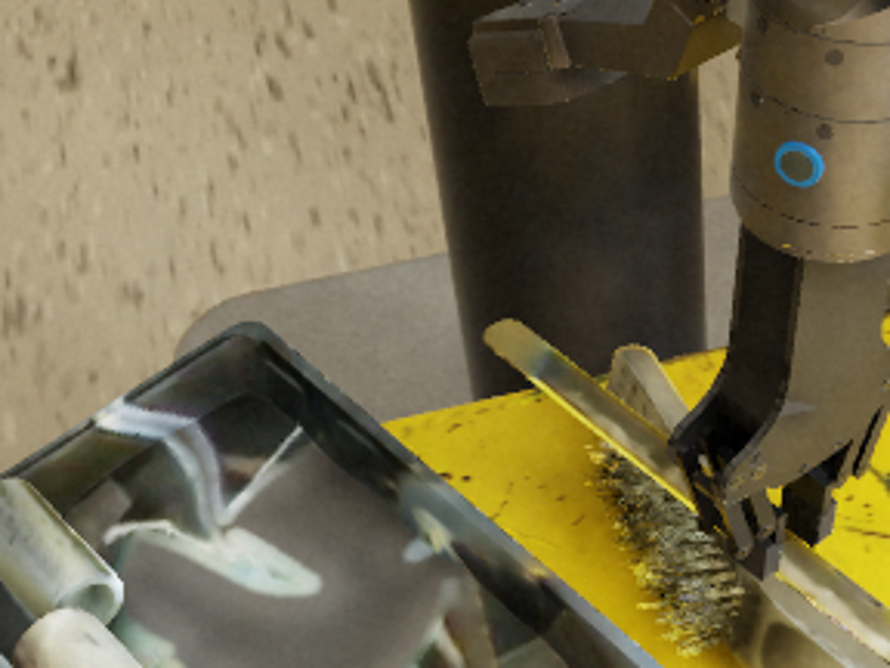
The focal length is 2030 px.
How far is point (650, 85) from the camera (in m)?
0.897
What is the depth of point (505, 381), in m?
1.032
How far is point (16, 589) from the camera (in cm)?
70.2
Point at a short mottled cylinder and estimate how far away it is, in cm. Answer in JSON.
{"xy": [4, 536], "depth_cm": 70.6}
